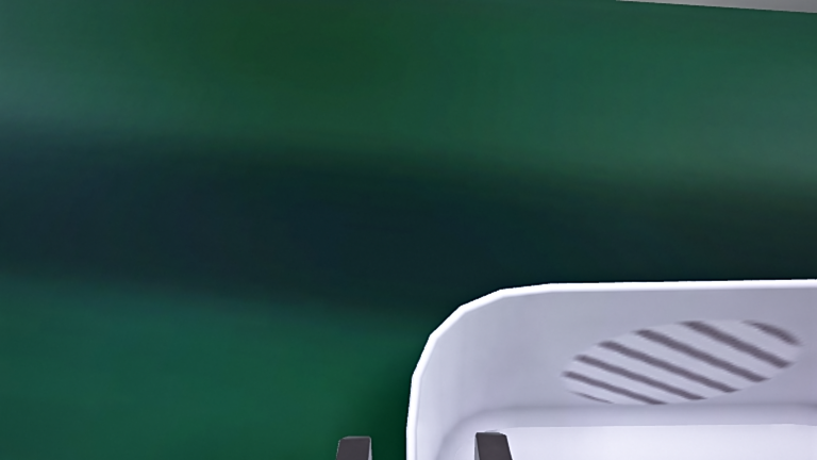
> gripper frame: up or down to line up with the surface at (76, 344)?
Down
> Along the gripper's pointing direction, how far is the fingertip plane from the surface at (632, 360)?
2.4 inches
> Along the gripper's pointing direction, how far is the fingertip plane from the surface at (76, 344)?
5.0 inches
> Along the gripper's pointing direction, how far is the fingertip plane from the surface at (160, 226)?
7.1 inches
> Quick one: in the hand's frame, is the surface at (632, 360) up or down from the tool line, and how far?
Down: 0.4 inches
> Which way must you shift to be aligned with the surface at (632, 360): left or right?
Right
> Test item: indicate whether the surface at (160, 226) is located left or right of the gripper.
Left
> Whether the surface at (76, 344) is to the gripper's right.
No
